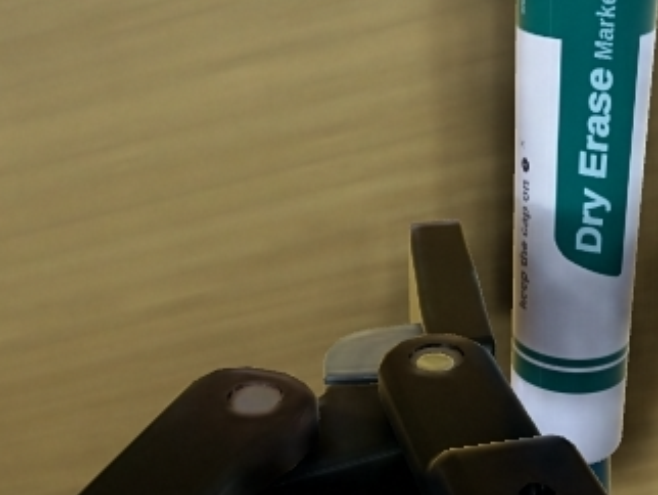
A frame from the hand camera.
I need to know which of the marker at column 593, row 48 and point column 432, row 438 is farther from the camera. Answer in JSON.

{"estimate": "marker at column 593, row 48"}

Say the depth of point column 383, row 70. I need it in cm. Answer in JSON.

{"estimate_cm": 17.4}

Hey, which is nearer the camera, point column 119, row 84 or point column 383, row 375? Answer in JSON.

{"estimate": "point column 383, row 375"}

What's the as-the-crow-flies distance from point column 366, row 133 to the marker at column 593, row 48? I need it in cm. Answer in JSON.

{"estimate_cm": 3.8}

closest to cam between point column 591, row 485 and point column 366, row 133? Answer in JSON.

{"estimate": "point column 591, row 485"}

